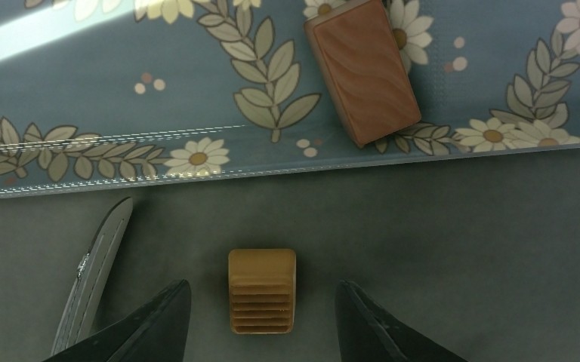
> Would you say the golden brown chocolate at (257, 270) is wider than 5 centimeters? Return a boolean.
False
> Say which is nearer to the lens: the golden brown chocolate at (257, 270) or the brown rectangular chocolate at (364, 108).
brown rectangular chocolate
